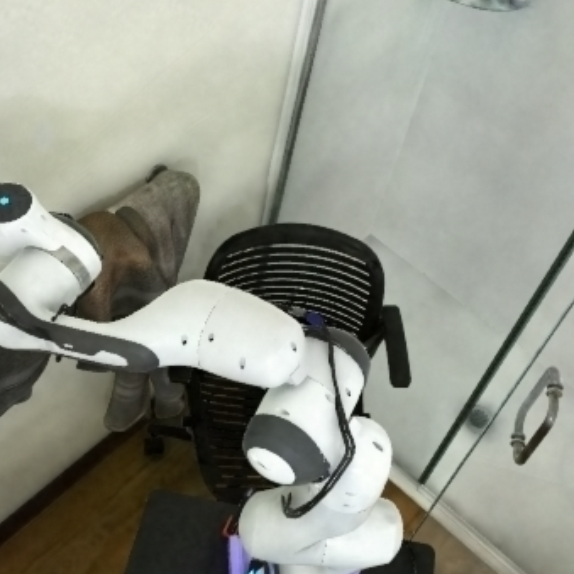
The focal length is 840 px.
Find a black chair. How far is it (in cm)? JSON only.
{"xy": [309, 234], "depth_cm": 206.2}
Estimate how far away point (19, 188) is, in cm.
110.6
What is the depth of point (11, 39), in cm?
122.7
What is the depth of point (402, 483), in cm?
261.5
